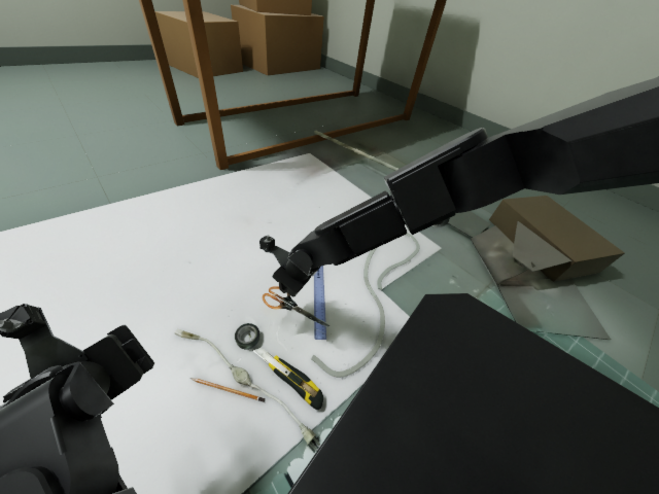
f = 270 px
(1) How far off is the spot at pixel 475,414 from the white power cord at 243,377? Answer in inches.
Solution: 17.3 in.
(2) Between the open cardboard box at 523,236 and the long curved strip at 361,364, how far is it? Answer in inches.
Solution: 28.2 in.
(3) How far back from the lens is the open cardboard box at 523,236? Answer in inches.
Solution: 36.0 in.
